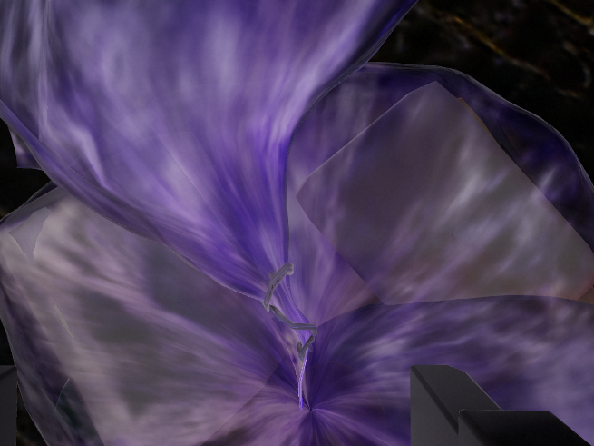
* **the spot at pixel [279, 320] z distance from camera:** 208 millimetres
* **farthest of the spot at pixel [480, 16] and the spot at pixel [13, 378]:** the spot at pixel [480, 16]
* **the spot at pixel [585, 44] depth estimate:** 325 millimetres
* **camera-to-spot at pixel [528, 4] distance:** 323 millimetres
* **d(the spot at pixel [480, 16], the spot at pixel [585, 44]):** 49 millimetres
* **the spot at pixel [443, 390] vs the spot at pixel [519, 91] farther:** the spot at pixel [519, 91]
